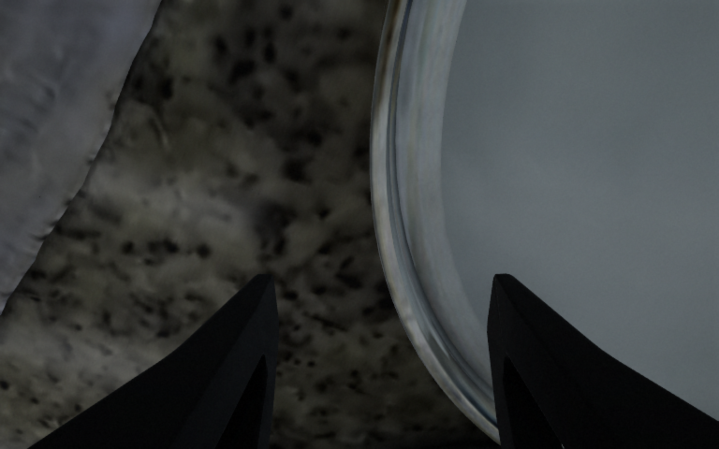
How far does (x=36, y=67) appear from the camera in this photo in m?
0.20

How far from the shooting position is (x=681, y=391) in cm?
22.7

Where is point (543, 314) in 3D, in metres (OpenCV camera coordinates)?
(0.027, 0.013, 0.094)

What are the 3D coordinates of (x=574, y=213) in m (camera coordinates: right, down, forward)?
(0.060, -0.003, 0.180)

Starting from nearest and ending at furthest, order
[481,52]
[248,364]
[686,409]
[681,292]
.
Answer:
[686,409], [248,364], [481,52], [681,292]

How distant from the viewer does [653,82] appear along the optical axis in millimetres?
157

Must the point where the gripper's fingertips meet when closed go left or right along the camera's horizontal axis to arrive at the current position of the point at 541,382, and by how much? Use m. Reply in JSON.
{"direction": "right", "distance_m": 0.020}

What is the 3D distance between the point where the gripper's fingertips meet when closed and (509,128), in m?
0.07

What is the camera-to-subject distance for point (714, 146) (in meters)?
0.17

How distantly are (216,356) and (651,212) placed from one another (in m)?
0.14

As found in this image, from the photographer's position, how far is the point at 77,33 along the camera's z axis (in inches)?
7.46

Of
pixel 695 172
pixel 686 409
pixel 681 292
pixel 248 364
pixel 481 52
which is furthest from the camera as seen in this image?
pixel 681 292

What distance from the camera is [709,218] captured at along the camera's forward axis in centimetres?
18.1

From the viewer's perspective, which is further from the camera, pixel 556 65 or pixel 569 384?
pixel 556 65

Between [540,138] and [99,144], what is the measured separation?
0.14 metres

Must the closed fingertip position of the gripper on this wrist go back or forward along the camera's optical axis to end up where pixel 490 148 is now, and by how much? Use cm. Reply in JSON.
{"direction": "forward", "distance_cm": 4.9}

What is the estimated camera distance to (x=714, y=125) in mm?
164

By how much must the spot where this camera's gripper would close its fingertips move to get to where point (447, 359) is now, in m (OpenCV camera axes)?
(0.024, 0.029, 0.087)

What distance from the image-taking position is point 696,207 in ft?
0.59

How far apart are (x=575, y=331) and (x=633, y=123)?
0.10m

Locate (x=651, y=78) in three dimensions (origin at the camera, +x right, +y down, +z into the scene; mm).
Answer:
(71, -36, 156)

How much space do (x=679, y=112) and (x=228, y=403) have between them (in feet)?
0.44

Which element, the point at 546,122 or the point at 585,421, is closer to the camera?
the point at 585,421

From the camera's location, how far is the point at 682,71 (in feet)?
0.51

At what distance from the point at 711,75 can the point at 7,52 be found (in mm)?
196

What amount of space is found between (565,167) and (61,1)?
15.0 cm

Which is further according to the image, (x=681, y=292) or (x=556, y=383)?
(x=681, y=292)
